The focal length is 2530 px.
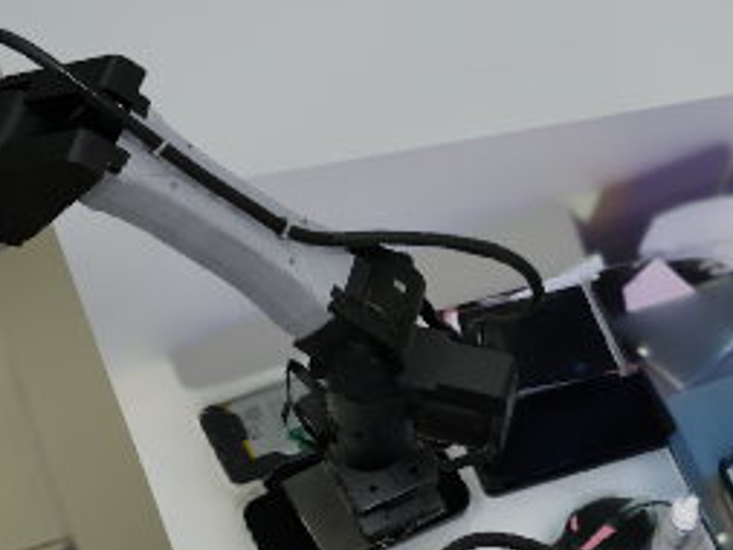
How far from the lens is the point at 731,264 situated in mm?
2030

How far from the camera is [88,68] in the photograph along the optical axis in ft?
5.231

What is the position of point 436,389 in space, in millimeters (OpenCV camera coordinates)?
(46, 76, 1678)

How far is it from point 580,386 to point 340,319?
39.0 cm

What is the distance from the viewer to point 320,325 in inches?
64.05

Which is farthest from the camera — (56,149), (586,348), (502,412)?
(586,348)

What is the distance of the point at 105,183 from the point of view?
156.8 cm

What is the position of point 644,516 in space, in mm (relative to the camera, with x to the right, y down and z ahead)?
(206, 179, 1870)

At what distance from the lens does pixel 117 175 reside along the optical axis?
156.1 cm

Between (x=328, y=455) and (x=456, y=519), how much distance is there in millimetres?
153

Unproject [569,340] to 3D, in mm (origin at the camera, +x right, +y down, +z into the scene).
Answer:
(159, 51, 1977)

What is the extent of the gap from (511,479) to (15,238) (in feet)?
1.550

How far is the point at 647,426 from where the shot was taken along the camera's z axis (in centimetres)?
193.5

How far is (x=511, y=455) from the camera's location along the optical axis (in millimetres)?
1917

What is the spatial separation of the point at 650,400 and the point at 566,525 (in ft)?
0.472

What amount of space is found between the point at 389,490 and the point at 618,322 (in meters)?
0.308

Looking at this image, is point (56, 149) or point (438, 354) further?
point (438, 354)

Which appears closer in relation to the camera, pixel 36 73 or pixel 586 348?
pixel 36 73

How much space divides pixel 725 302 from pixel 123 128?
2.056 ft

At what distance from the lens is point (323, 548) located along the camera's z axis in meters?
1.855

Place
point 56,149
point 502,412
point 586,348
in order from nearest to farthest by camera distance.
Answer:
point 56,149 < point 502,412 < point 586,348

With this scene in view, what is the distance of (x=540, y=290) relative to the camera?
5.665 ft

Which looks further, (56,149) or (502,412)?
(502,412)
